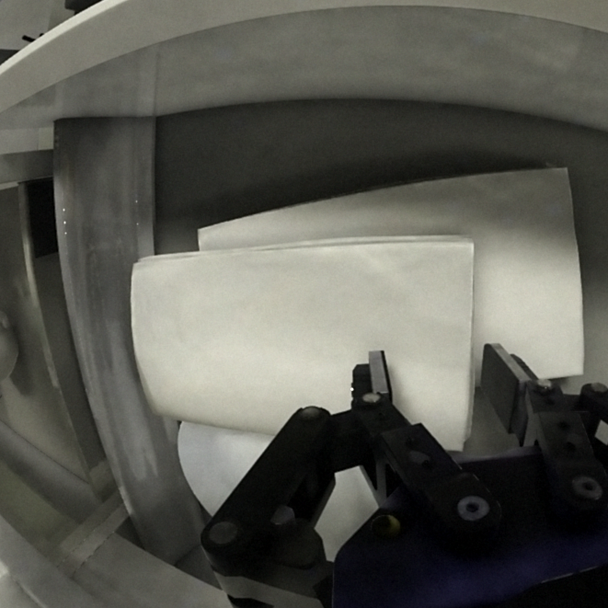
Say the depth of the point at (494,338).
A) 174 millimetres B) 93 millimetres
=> A) 174 millimetres
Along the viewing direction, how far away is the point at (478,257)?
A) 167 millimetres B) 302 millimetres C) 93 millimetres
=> A) 167 millimetres
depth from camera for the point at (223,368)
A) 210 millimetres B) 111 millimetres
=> A) 210 millimetres
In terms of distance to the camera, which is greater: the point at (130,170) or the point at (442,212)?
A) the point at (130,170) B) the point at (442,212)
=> A) the point at (130,170)
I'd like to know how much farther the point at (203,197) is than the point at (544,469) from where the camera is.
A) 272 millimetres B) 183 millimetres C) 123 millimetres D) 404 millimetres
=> B) 183 millimetres
